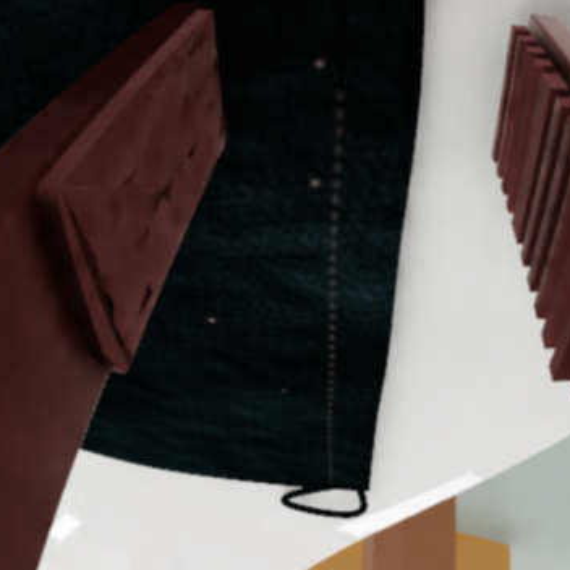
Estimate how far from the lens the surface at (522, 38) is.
5.8 centimeters
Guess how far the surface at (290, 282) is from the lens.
10.8 centimeters
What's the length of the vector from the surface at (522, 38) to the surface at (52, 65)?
7.3 centimeters
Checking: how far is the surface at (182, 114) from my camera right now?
6.2 centimeters
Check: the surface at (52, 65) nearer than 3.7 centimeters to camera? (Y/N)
N
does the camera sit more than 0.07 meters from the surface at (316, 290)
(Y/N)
Y
